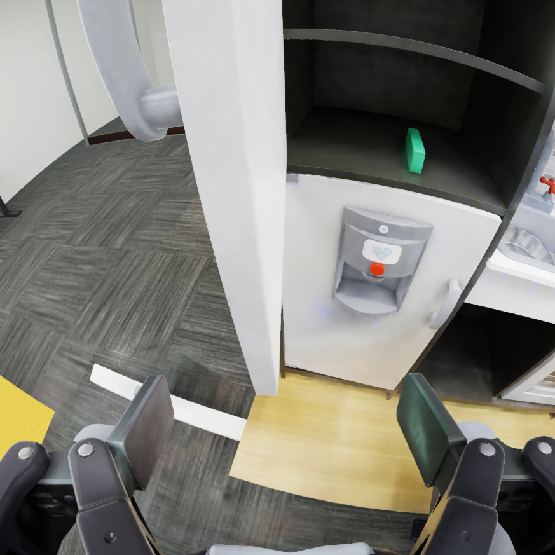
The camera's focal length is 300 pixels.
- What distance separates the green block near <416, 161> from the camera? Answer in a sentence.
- The green block near <416, 161> appears at a camera distance of 30 cm.
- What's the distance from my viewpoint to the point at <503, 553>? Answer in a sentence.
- Looking through the camera, the point at <503, 553> is about 16 cm away.
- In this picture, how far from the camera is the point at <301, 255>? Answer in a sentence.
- As far as I can tell, the point at <301, 255> is 43 cm from the camera.
